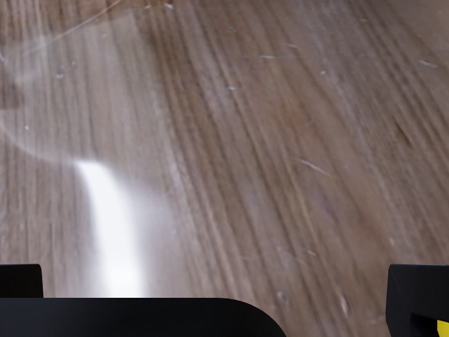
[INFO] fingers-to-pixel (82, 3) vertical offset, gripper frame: up: 3.5 inches
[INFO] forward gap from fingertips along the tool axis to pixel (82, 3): 7.4 inches
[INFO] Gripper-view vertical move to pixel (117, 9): up
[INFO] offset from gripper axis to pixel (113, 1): left: 2.4 inches, then up: 3.6 inches
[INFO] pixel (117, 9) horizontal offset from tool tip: left: 2.3 inches
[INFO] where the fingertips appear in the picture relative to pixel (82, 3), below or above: below
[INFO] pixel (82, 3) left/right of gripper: left
